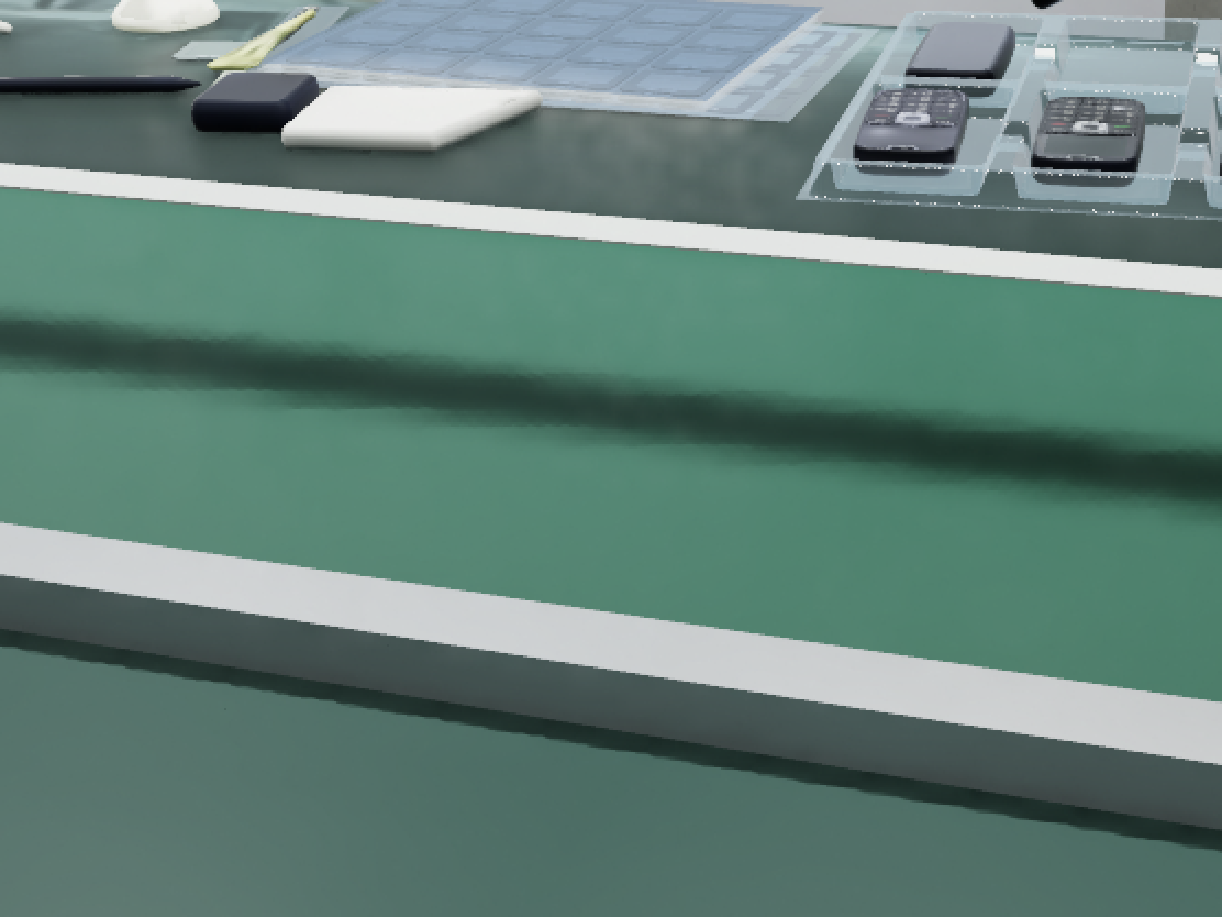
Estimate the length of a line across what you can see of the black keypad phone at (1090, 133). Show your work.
Actual span ≈ 5.4 cm
Edge pixels: (1037, 131), (1144, 136)
Span in the image = √((1144 − 1037)² + (136 − 131)²) = 107 px
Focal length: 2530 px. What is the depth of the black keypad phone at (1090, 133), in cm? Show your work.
Depth = focal length × actual span ÷ span in the image = 2530 × 5.4 ÷ 107 = 127.7 cm
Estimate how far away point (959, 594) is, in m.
0.856
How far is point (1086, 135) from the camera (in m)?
1.303
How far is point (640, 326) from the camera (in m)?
1.112
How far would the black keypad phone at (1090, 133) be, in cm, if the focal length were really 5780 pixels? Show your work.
Depth = focal length × actual span ÷ span in the image = 5780 × 5.4 ÷ 107 = 291.7 cm
